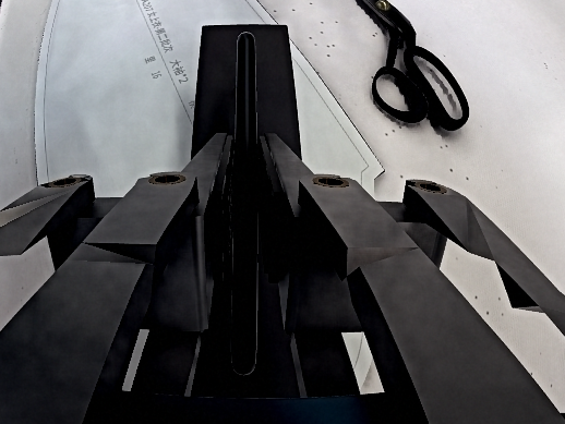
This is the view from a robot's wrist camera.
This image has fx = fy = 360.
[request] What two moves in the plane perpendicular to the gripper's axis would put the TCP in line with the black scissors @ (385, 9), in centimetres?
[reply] 14.0 centimetres to the right and 11.7 centimetres up
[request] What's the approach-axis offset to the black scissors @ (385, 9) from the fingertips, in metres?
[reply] 0.225 metres
